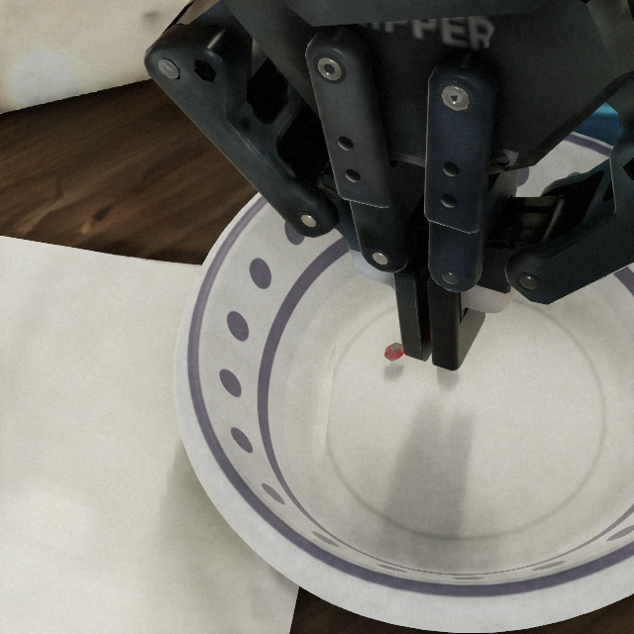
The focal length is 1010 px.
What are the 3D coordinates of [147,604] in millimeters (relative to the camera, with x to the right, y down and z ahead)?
(-43, 73, 256)

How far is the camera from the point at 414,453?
0.912 feet

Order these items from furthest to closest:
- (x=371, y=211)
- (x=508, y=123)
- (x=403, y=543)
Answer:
(x=403, y=543), (x=371, y=211), (x=508, y=123)

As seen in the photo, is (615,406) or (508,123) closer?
(508,123)

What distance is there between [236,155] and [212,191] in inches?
4.70

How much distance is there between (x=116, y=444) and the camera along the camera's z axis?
0.933 feet

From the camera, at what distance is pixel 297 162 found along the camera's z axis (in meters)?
0.243

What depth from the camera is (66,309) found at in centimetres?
31.1

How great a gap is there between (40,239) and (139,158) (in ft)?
0.155

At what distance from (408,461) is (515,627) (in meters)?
0.069

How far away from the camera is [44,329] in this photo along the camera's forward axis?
0.307m

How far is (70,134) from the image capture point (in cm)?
37.3

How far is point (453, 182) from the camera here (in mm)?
198

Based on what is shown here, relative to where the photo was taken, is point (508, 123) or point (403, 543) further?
point (403, 543)

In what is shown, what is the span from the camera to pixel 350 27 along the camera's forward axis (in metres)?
0.188

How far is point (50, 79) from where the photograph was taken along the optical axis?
0.376 meters

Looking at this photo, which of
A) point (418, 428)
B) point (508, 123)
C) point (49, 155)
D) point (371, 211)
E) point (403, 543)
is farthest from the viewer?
point (49, 155)

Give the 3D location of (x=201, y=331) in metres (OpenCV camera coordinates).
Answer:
(-0.030, 0.004, 0.261)

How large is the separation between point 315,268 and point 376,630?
0.105 meters

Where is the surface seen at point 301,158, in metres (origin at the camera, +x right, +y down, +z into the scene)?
(-0.004, -0.038, 0.244)

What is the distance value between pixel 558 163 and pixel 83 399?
0.153m

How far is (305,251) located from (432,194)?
9.6 centimetres

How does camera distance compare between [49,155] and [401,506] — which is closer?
[401,506]
